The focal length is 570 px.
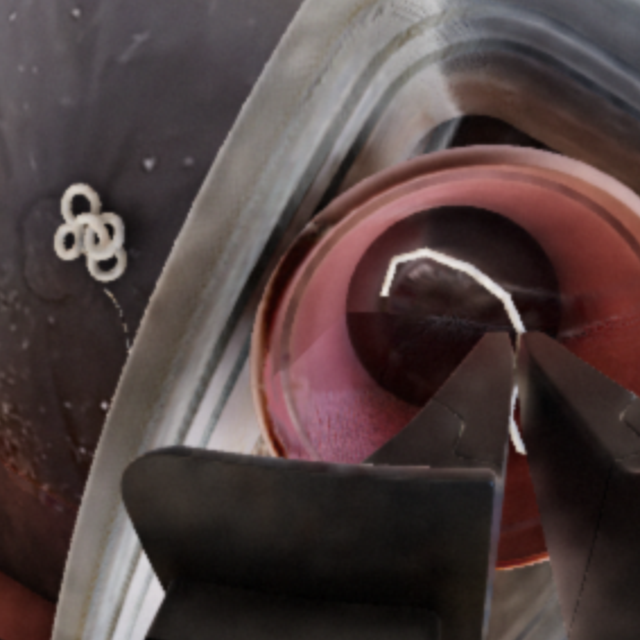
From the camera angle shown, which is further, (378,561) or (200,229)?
(200,229)

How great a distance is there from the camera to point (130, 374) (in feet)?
0.371

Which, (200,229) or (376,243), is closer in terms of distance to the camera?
(200,229)

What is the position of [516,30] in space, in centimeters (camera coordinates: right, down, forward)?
(4.0, -6.0, 10.2)

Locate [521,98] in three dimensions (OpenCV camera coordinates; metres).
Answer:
(0.053, -0.059, 0.136)

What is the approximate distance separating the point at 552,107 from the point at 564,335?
0.077 meters

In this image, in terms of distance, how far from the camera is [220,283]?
0.109 m

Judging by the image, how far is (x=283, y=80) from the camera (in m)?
0.093

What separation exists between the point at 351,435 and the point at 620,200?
94 millimetres

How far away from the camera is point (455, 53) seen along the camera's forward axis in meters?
0.112

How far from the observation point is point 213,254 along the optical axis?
10.4cm

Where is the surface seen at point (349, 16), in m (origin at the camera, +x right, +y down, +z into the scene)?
(0.003, -0.052, 0.088)

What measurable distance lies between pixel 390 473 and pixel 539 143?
0.515ft

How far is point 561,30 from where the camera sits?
0.095 metres

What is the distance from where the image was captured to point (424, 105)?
0.137m

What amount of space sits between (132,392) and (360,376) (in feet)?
0.285

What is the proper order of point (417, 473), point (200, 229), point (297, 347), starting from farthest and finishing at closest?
point (297, 347) → point (200, 229) → point (417, 473)

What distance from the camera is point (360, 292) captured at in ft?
0.597

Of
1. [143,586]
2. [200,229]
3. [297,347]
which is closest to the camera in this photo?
[200,229]

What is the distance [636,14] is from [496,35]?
0.113ft

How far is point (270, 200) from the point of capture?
0.348ft

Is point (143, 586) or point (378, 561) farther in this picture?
point (143, 586)
